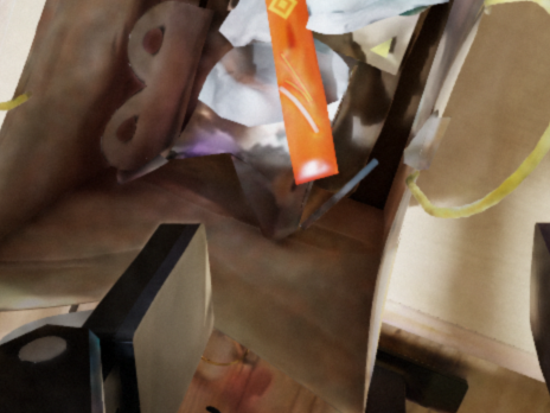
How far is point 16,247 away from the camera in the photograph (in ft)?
1.322

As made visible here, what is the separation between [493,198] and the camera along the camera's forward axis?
18.2cm

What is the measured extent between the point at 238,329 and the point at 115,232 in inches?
4.90

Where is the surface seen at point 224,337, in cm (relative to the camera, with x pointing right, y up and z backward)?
(-9.8, -26.9, -155.9)

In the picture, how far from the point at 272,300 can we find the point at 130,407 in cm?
26.9

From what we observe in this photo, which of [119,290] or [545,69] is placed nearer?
[119,290]

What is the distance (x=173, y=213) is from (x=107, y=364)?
38.1 cm

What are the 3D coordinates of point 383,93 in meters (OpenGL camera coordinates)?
(0.082, 0.086, -0.544)

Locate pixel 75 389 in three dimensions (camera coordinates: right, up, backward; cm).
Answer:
(-2.0, -1.9, -8.1)

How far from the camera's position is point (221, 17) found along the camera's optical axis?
55.3cm

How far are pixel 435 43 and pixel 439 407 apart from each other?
0.983 m

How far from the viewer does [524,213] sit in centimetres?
65.0

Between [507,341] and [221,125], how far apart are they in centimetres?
35.2

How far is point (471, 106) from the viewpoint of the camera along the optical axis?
2.089ft

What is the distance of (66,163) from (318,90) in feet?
0.532

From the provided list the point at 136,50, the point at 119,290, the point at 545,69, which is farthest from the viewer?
the point at 545,69

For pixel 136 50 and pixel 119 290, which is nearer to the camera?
pixel 119 290

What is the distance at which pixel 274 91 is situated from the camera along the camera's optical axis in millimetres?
441

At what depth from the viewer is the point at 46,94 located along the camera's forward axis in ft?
1.223

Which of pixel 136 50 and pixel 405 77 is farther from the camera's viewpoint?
pixel 405 77

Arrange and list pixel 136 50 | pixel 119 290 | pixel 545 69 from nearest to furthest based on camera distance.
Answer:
pixel 119 290 < pixel 136 50 < pixel 545 69

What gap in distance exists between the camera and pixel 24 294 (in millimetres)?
341

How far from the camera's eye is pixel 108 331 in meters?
0.096
